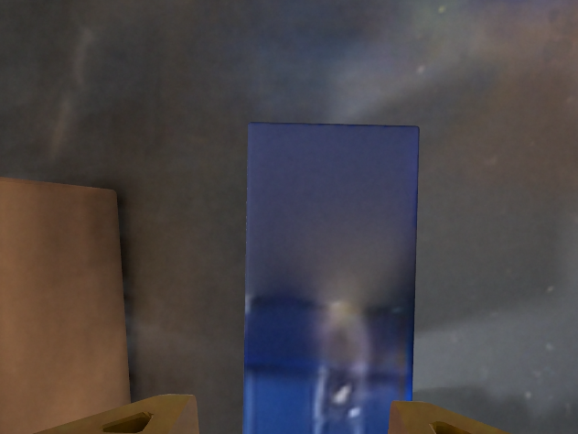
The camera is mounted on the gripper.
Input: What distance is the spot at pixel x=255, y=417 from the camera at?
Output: 18.4 cm
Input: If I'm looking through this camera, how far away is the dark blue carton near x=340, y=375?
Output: 18.5 cm
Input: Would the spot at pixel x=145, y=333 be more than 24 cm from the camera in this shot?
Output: yes
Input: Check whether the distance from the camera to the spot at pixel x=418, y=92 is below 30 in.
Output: yes
